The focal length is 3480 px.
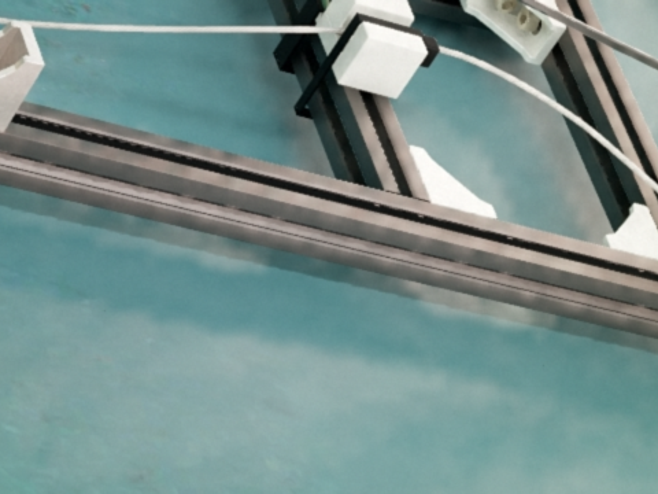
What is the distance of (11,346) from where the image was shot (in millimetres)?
1048

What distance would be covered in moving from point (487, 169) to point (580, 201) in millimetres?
42

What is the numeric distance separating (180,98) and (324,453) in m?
0.169

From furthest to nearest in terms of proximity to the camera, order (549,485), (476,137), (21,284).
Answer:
1. (476,137)
2. (549,485)
3. (21,284)

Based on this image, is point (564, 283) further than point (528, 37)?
No

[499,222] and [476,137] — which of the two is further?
[476,137]

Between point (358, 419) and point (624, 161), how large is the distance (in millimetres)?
170

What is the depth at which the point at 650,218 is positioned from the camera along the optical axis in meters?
1.237

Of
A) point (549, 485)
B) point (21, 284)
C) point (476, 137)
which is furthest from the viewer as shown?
point (476, 137)

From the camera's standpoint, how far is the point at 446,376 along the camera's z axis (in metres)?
1.159

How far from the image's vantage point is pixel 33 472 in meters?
1.009

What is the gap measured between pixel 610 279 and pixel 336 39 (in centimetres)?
12.5

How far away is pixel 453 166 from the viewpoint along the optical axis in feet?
4.151

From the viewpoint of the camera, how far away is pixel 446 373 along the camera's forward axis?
116.0cm

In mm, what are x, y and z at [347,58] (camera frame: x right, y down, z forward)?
(6, -64, 1185)

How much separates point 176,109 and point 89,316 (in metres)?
0.137

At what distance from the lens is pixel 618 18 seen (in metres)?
1.425

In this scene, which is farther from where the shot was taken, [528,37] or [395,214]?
[528,37]

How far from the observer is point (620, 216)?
1255mm

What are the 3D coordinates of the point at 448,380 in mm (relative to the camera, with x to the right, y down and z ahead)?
(40, 45, 1158)

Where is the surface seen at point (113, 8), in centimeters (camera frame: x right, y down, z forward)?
(-7.6, -8.4, 122.5)

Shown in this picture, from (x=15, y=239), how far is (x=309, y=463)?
116 mm

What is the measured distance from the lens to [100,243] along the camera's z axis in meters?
1.113
